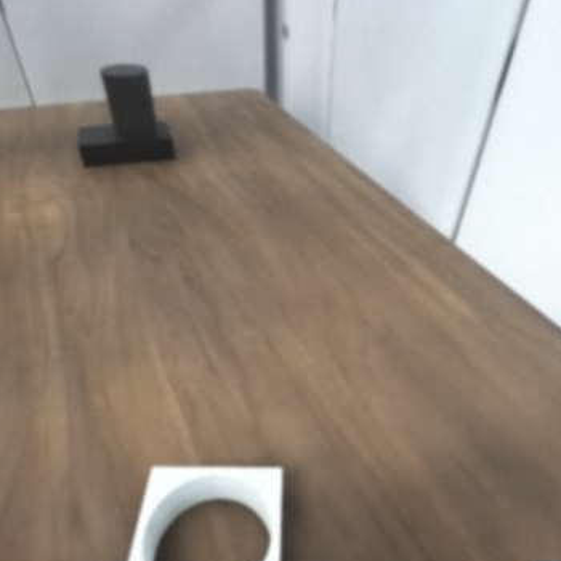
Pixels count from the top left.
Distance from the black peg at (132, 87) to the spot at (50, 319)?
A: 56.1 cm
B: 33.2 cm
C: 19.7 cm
B
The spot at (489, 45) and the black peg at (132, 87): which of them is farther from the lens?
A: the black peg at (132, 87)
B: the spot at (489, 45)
A
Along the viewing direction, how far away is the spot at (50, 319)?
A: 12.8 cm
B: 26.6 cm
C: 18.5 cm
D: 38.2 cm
D
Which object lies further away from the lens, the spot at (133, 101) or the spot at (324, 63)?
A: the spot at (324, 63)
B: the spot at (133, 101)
A
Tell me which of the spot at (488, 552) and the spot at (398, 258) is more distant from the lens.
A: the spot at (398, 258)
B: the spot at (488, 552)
A
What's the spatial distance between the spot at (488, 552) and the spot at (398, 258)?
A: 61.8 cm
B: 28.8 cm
B
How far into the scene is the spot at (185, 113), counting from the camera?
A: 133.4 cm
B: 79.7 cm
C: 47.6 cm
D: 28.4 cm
B
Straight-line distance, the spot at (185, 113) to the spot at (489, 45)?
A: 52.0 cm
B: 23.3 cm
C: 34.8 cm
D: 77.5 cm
A
